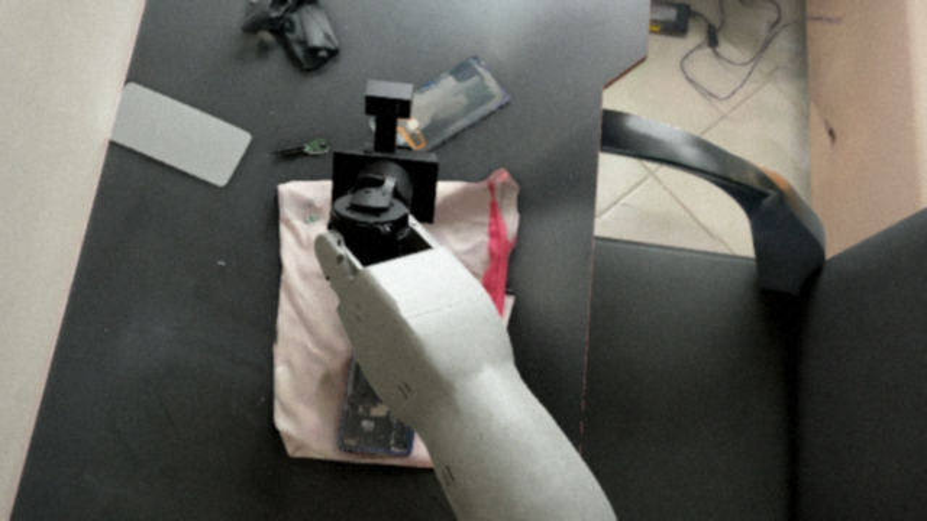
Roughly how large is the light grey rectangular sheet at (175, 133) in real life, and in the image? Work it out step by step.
Real span ≈ 15.7 cm
Edges: (114, 107), (238, 160)
Apparent span = √((238 − 114)² + (160 − 107)²) = 135 px
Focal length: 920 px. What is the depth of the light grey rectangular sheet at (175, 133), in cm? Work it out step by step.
Distance = focal length × real span / apparent span = 920 × 15.7 / 135 = 107.0 cm
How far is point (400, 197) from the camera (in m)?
0.83
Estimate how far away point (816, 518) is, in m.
1.15
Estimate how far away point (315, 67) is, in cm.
106.7
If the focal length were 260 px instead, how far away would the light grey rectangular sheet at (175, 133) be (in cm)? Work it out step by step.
Distance = focal length × real span / apparent span = 260 × 15.7 / 135 = 30.2 cm
